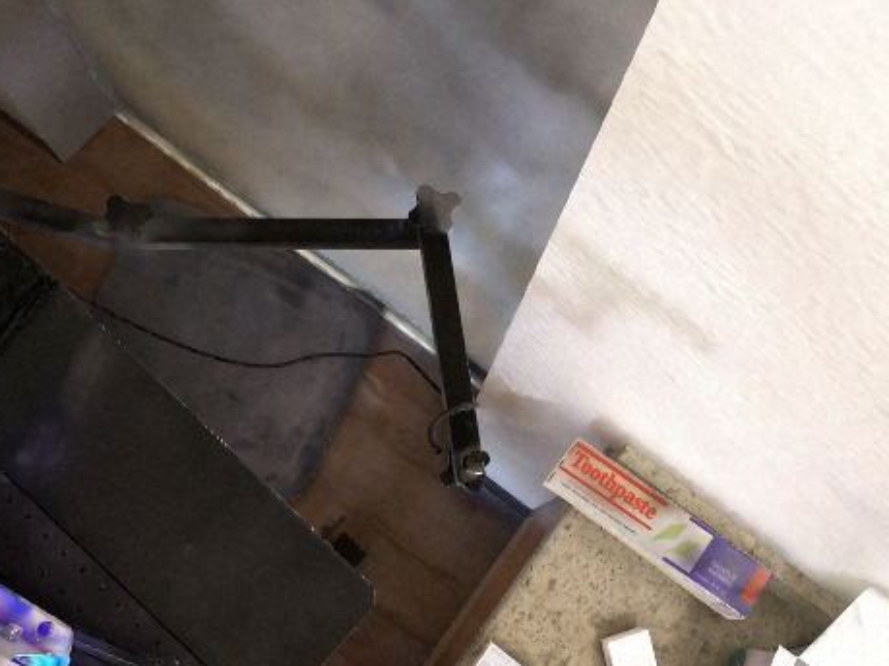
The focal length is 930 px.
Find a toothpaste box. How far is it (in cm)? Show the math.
Pixel: (680, 531)
Opposite edges: (559, 462), (757, 600)
Apparent size = √((757 − 559)² + (600 − 462)²) = 241 px
Physical size ≈ 22.6 cm
Distance from the camera = focal length × physical size ÷ apparent size = 930 × 22.6 ÷ 241 = 87.2 cm
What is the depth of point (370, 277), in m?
1.745
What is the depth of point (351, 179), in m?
1.340
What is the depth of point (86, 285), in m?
1.795
